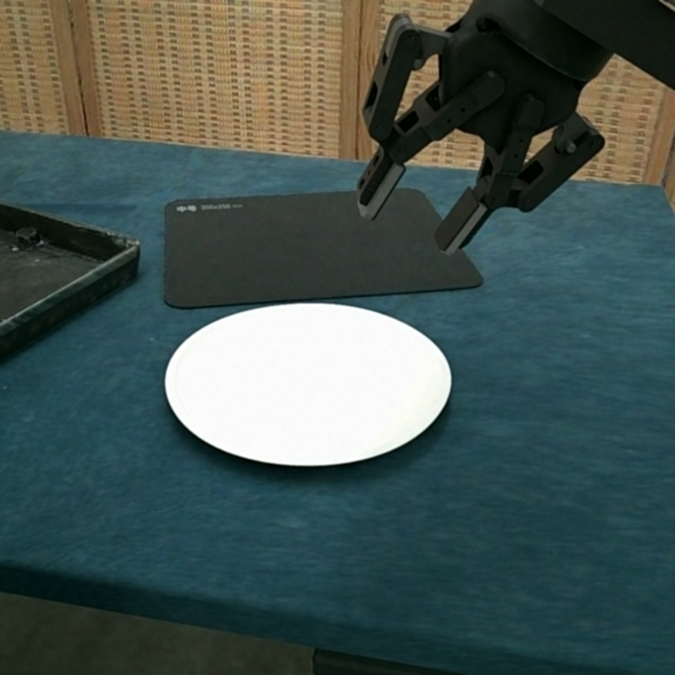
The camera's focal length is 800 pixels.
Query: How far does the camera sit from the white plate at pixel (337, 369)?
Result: 62.9 cm
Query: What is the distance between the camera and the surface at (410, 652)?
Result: 43.5 cm
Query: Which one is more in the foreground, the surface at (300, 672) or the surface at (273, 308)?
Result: The surface at (273, 308)
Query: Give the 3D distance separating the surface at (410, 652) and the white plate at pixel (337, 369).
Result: 24.6 cm
